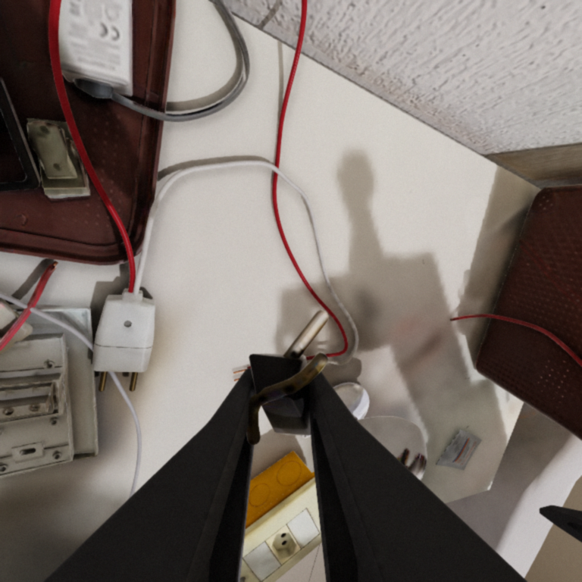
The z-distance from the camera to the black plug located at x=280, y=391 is 84 millimetres.
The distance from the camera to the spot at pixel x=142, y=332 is 203 millimetres.
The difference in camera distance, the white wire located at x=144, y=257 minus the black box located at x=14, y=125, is 55 millimetres.
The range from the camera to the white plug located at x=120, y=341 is 198 millimetres.
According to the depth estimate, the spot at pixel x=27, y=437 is 196 millimetres from the camera.
